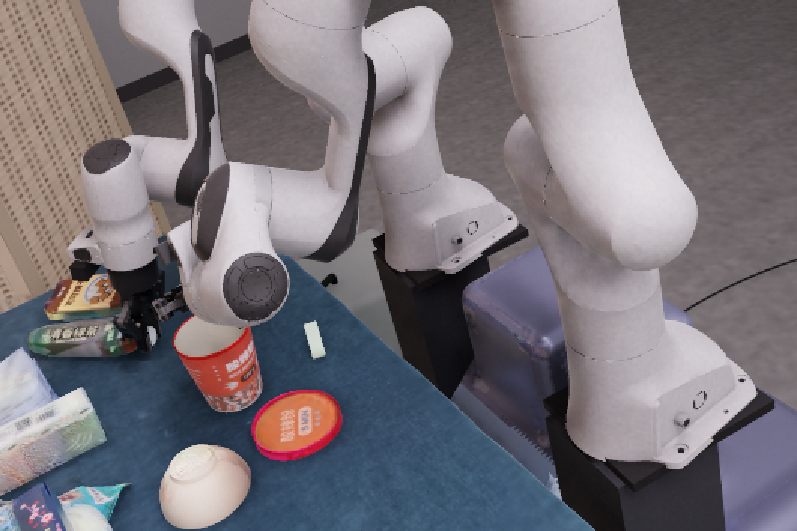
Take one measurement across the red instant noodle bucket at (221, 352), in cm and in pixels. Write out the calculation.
Actual size ~ 9.7 cm
Edges: (192, 378), (252, 341)
Size in pixels = sqrt((252 - 192)**2 + (378 - 341)**2) = 70 px
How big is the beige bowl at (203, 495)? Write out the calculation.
Actual size ~ 11.4 cm
Edges: (168, 520), (235, 452)
Size in pixels = sqrt((235 - 168)**2 + (520 - 452)**2) = 95 px
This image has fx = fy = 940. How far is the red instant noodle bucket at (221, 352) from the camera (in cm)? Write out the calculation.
Depth = focal length * actual size / size in pixels = 940 * 9.7 / 70 = 130.3 cm
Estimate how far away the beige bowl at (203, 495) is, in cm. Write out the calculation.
Depth = focal length * actual size / size in pixels = 940 * 11.4 / 95 = 112.8 cm
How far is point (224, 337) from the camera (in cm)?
137.8
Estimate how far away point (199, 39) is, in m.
1.369
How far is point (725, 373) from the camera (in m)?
1.086
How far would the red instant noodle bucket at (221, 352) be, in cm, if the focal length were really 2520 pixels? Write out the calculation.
Depth = focal length * actual size / size in pixels = 2520 * 9.7 / 70 = 349.2 cm
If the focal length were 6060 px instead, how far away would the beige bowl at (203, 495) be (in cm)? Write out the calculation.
Depth = focal length * actual size / size in pixels = 6060 * 11.4 / 95 = 727.2 cm
